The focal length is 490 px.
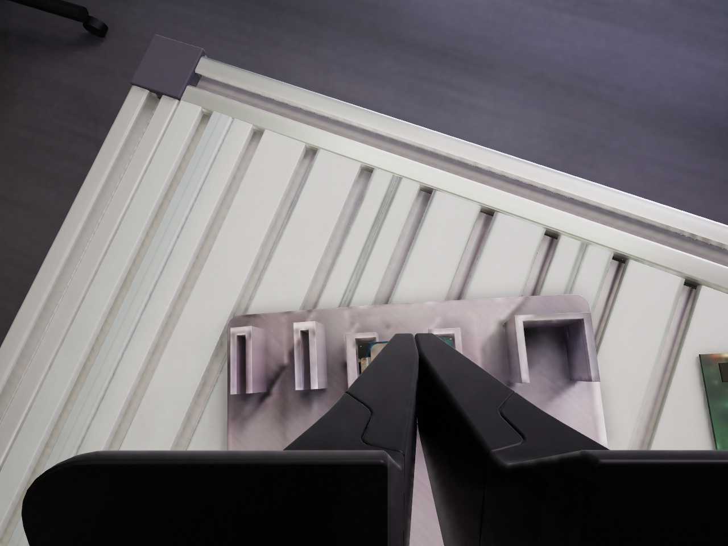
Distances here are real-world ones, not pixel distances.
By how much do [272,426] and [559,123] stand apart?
1.074 metres

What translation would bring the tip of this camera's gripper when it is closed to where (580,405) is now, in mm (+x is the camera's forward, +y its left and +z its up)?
(154, -106, -53)

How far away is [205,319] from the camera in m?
0.310

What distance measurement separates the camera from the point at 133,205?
33.1 centimetres

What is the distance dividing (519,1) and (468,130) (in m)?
0.350

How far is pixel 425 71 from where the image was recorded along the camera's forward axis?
1197mm

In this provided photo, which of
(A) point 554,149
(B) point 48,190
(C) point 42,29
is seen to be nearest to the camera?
(A) point 554,149

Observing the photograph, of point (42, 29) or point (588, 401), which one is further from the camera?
point (42, 29)

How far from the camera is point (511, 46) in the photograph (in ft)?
3.866

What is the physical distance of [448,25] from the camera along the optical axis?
3.969ft

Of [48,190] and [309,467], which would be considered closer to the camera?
[309,467]

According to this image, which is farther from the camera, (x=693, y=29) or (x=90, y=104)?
(x=90, y=104)

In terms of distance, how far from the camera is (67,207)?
1264 mm

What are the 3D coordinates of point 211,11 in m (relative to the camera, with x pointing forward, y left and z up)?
(1.308, 0.404, 0.694)

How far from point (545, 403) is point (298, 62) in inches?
46.45

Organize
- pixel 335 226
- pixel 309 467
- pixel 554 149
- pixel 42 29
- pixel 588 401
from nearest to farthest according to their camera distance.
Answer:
pixel 309 467
pixel 588 401
pixel 335 226
pixel 554 149
pixel 42 29

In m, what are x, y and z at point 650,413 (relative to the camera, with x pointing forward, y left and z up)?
(0.276, -0.160, -0.079)

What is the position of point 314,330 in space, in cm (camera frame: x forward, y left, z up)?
(26.9, 2.7, -3.1)

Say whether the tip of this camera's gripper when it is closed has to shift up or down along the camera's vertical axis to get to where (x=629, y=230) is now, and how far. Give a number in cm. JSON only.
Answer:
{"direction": "up", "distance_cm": 4.5}

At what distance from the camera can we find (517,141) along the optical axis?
113.7 cm

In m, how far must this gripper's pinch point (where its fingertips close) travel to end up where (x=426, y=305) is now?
0.177

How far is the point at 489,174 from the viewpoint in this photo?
31.4 cm

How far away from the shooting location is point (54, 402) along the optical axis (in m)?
0.312

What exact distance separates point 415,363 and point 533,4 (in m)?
1.345

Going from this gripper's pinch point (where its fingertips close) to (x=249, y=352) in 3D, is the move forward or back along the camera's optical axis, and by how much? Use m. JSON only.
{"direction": "forward", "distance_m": 0.160}

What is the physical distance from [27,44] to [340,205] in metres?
1.519

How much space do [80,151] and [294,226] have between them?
1230 millimetres
